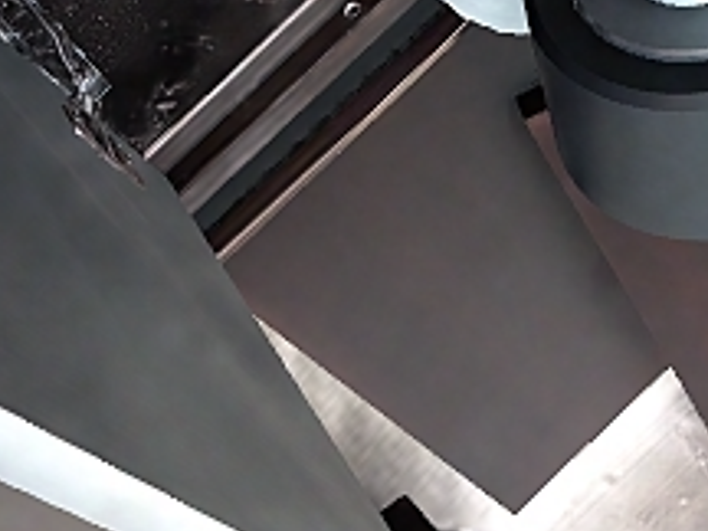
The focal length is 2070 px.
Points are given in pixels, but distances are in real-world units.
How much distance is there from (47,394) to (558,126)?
15.1 cm

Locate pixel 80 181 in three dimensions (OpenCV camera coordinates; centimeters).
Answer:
(-10.0, -3.1, 76.9)

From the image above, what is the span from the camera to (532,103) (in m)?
1.035

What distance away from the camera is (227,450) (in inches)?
27.11

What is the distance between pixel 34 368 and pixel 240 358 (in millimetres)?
277

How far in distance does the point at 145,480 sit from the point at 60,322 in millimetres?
60

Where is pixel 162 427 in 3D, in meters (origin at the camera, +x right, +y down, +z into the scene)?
(-0.058, 0.049, 0.629)

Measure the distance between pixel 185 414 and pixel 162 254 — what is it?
0.532ft

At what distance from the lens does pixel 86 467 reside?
1.783 ft

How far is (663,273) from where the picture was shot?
1.184 metres

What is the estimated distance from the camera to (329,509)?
77.7cm

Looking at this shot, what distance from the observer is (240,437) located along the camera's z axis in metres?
0.721

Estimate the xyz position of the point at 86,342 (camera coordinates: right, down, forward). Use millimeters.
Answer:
(-79, 23, 616)

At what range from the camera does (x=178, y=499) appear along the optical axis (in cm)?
58.9

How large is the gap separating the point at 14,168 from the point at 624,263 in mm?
547

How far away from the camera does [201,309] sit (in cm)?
81.6

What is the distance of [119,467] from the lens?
557 millimetres
